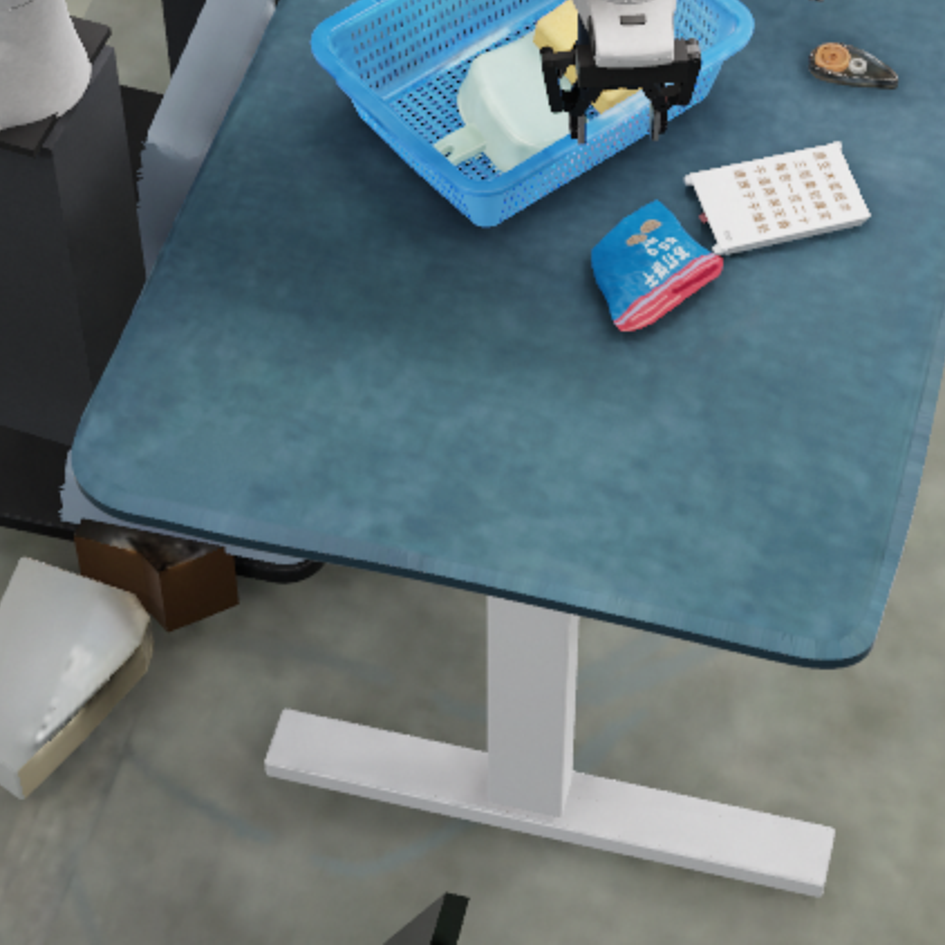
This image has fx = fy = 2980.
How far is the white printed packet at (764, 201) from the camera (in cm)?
279.3
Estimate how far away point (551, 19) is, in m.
2.823
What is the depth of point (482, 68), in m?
2.790
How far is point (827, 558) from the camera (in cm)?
249.8
